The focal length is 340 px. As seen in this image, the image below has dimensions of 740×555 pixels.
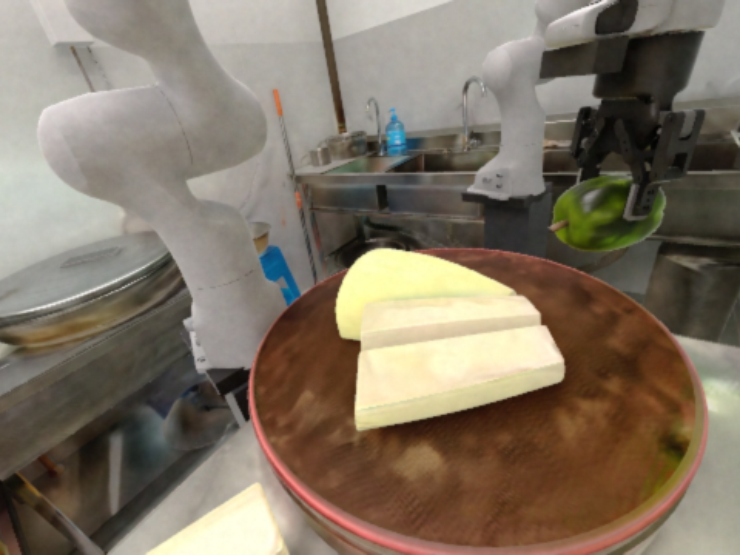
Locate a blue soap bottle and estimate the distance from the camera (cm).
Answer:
[398,136], 201.2 cm

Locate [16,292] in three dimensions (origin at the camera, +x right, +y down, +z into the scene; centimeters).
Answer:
(-101.8, 4.2, 91.0)

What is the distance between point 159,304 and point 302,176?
3.915 ft

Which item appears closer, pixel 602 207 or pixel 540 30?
pixel 602 207

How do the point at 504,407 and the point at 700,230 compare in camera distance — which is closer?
the point at 504,407

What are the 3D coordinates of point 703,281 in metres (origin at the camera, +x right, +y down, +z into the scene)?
(1.066, 0.012, 1.148)

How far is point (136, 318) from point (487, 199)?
111.2 cm

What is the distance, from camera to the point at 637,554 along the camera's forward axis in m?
0.276

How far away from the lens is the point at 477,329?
35.1cm

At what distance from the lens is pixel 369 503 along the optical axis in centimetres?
26.4

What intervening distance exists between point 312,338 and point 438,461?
0.230 m

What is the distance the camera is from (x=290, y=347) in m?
0.445

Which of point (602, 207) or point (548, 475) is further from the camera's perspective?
point (602, 207)

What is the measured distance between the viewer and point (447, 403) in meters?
0.296

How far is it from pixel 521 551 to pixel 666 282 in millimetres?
1365

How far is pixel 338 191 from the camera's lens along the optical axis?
6.401ft

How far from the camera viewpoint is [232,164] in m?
0.447

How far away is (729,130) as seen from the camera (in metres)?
1.351
